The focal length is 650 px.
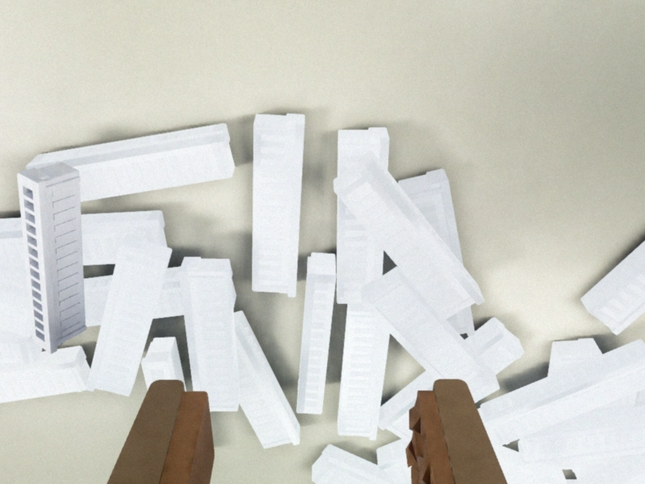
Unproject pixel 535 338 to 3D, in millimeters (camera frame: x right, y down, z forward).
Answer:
(40, 18, 122)

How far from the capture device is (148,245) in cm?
10.4

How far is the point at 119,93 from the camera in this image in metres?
0.10

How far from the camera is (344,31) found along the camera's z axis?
9.4 cm

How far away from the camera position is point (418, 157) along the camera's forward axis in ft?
0.34

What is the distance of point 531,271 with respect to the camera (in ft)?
0.38

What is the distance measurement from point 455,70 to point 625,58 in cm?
2.5

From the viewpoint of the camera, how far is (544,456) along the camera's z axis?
4.89 inches

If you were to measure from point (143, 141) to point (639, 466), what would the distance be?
113 mm

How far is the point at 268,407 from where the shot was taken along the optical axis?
0.408 feet

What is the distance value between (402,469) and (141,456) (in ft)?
0.24

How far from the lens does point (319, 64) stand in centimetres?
9.6

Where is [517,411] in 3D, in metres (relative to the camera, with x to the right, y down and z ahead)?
(0.035, 0.031, 0.117)

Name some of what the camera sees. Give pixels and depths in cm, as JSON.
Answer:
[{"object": "loose white connector", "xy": [637, 362], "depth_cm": 11.2}]
